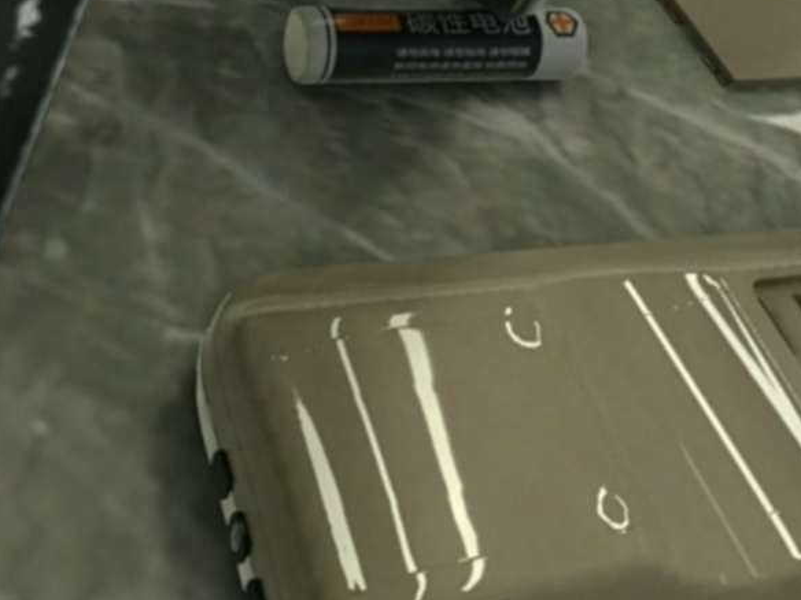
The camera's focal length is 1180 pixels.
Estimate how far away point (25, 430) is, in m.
0.115
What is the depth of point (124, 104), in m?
0.150
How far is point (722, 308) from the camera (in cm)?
11.6
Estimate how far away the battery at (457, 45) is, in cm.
16.8
